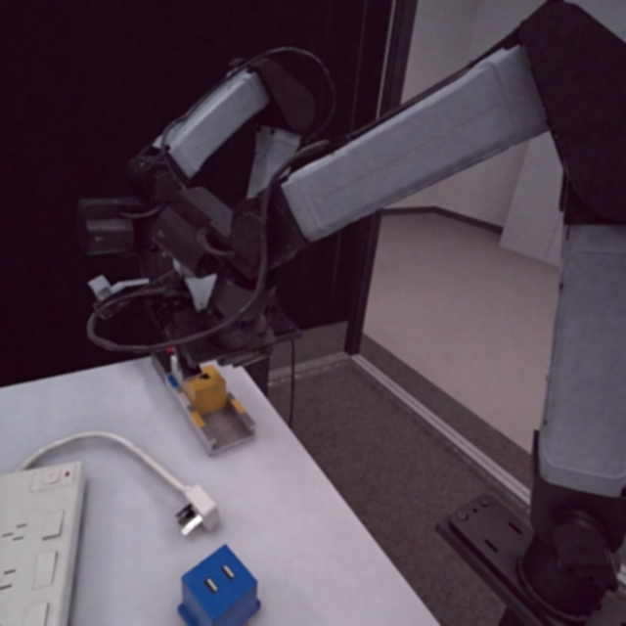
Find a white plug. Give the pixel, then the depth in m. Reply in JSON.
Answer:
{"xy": [201, 502], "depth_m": 0.416}

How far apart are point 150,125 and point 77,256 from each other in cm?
48.6

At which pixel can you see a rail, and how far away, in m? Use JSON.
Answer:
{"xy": [218, 437], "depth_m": 0.534}

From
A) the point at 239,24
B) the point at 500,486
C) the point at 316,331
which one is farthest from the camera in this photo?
the point at 316,331

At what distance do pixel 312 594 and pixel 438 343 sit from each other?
1842mm

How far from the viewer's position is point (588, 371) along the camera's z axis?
0.938ft

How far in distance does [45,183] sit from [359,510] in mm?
1297

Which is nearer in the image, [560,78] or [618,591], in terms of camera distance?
[560,78]

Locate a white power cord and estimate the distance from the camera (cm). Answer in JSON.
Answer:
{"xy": [117, 437], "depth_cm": 50.0}

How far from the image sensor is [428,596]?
3.245ft

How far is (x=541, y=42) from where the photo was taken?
220 millimetres

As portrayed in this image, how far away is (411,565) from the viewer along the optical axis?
105.2 cm

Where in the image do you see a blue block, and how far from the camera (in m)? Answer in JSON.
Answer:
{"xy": [213, 589], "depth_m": 0.335}

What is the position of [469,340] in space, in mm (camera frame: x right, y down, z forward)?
(799, 143, 2171)

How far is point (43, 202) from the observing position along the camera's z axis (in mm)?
1240

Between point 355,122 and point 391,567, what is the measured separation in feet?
5.599

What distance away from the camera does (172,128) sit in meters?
0.620

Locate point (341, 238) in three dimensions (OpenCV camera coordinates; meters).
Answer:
(0.135, -0.350, 1.981)

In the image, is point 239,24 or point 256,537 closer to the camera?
point 256,537

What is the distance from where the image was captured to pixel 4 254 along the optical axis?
1240 mm

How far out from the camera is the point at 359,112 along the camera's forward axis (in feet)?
5.735
